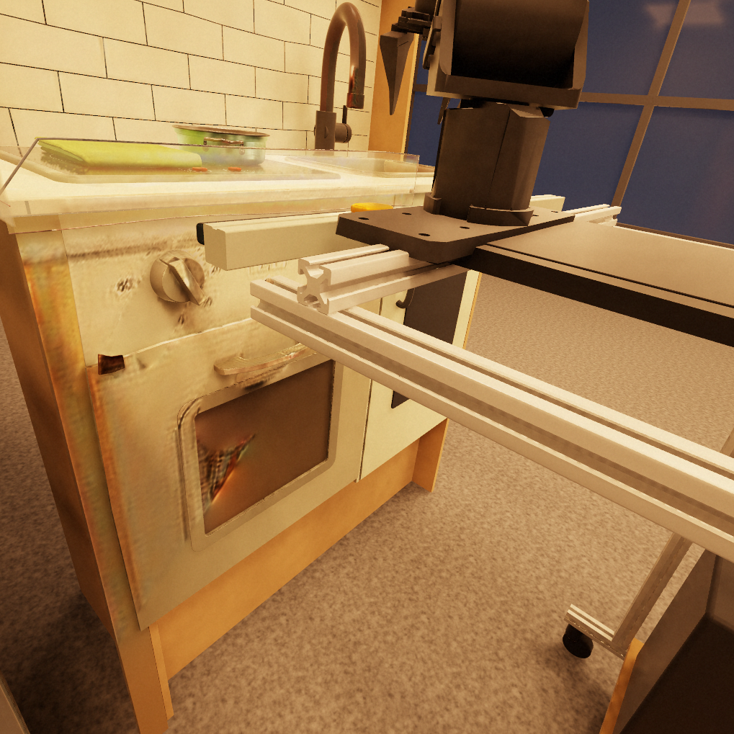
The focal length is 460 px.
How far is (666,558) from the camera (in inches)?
22.58

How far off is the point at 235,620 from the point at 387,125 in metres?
0.848

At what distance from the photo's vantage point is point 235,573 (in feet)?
2.142

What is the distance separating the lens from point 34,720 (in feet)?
1.875

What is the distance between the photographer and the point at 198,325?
389 millimetres

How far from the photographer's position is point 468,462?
1.111 m

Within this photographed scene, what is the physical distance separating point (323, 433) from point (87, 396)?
0.994 ft

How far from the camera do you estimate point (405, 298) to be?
0.600 metres

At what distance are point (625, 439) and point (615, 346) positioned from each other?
77.78 inches

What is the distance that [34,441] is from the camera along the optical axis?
3.342 ft

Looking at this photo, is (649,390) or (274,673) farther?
(649,390)

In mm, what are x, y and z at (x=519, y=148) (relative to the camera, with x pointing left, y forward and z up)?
(-85, 255, 121)

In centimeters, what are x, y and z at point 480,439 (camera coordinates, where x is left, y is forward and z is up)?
(-29.5, 119.8, -19.0)

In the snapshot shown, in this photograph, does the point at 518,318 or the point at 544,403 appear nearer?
the point at 544,403

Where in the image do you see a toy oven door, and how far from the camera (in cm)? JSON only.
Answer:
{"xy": [198, 426], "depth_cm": 43.0}

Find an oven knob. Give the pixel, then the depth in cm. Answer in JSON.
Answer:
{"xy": [168, 278], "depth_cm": 33.8}

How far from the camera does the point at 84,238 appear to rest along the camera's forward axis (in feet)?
0.978

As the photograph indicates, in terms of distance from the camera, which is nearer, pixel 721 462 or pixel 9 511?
pixel 721 462

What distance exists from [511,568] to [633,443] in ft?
2.685
